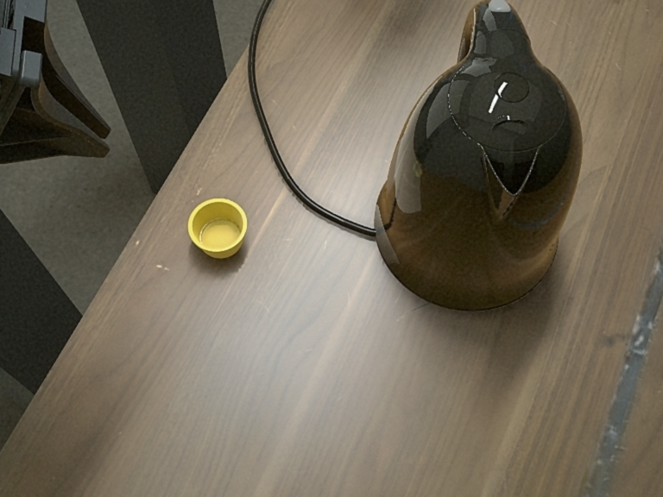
In camera coordinates, the yellow cup at 221,237 has a depth of 83.7 centimeters.
Judging by eye, point 641,469 is 75.4 centimeters from the camera.
In this image, the depth of the black kettle at 501,204 is roughly 64.4 centimeters.
Of point 40,340 and point 423,17, the one sitting further away is point 40,340.
